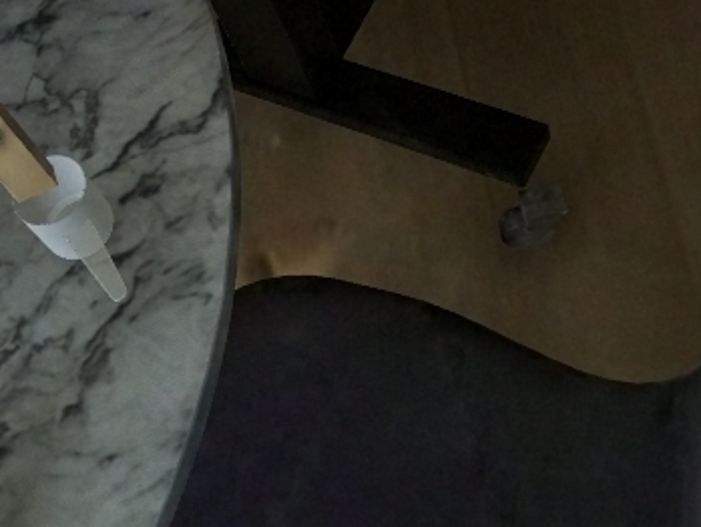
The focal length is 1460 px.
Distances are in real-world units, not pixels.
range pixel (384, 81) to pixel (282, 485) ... 66 cm
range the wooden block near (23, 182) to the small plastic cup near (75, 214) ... 4 cm
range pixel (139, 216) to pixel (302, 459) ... 29 cm
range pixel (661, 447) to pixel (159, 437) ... 37 cm
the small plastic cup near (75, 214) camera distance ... 82 cm
